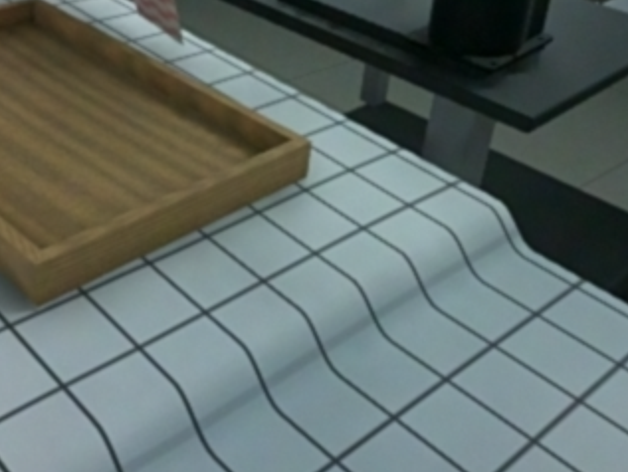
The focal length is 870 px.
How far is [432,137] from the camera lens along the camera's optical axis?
2.323 feet

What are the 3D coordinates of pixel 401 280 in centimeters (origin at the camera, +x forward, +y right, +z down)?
(46.8, 4.6, 2.3)

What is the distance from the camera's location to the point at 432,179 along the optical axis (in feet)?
1.790

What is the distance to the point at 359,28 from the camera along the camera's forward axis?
695 millimetres

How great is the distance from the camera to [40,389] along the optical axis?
365 mm

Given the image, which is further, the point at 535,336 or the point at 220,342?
the point at 535,336

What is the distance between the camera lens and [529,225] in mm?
1459

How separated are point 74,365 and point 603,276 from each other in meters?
1.123

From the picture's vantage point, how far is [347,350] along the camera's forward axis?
435 millimetres

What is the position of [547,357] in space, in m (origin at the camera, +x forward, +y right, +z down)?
(0.453, 0.117, 0.060)

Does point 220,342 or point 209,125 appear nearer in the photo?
point 220,342

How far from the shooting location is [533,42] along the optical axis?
26.47 inches

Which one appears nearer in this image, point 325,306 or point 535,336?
point 325,306

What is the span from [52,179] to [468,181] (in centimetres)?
36.3

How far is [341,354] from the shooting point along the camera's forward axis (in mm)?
432

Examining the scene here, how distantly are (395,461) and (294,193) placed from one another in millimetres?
182

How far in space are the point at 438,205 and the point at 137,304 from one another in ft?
0.644

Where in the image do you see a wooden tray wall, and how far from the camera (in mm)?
(6,250), 408 mm
